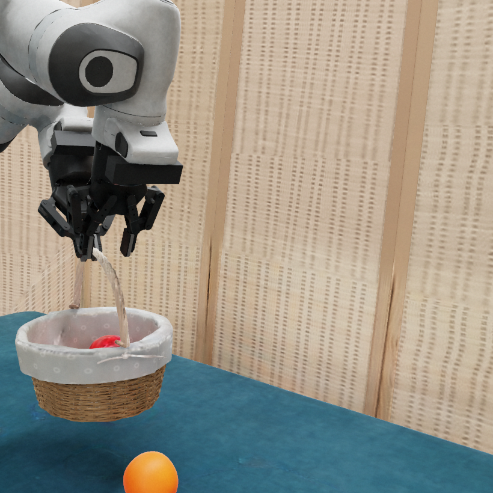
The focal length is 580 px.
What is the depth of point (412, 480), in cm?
90.0
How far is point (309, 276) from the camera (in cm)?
139.5
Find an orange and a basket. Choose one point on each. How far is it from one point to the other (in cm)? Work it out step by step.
Orange: pixel (146, 492), depth ≈ 75.9 cm
Basket: pixel (112, 395), depth ≈ 79.4 cm
Difference across the image ≈ 13.0 cm
Depth difference = 79.4 - 75.9 = 3.5 cm
Total distance = sqrt(difference across the image^2 + depth difference^2) = sqrt(13.0^2 + 3.5^2) = 13.5 cm
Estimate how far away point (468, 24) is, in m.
1.138
